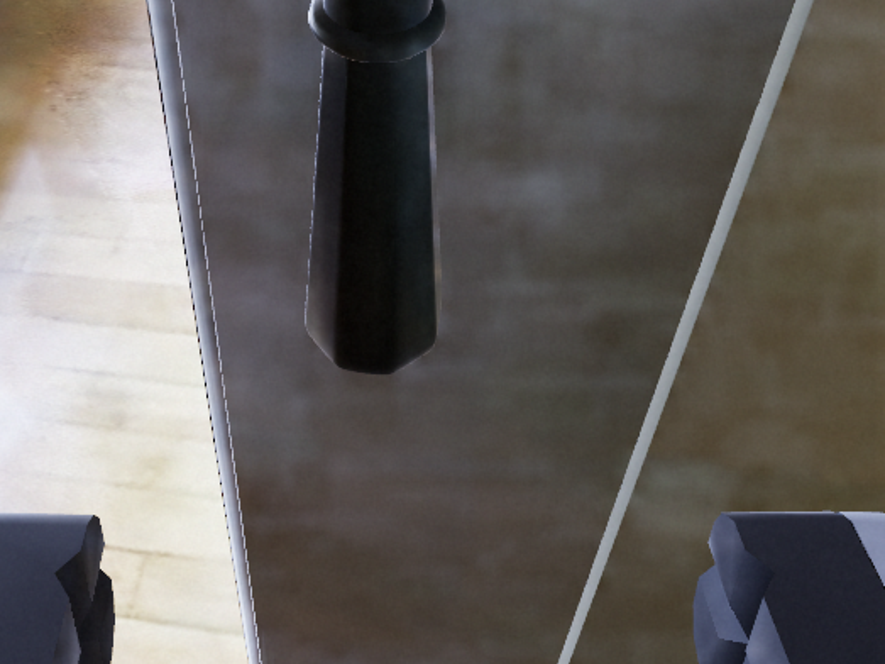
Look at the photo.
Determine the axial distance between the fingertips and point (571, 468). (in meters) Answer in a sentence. In the gripper's forward direction, the gap from the tips to point (571, 468) measures 0.145 meters.
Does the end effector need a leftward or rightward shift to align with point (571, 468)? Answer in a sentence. Horizontally, point (571, 468) is offset from the gripper to the right.
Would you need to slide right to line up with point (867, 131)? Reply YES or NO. YES.
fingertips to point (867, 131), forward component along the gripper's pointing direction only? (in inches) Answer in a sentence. The axial distance from the jaws to point (867, 131) is 4.4 inches.
